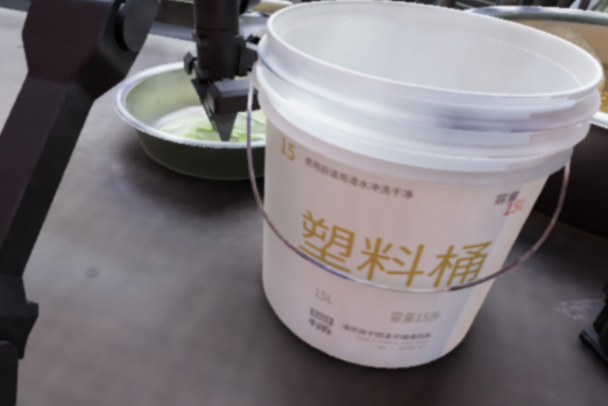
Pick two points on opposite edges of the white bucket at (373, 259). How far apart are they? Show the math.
Actual size ≈ 38.9 cm
Edges: (363, 364), (444, 7)
Size in the image = √((444 - 363)² + (364 - 7)²) = 366 px
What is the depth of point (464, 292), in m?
0.42
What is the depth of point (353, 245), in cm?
39.1
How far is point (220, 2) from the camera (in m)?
0.57
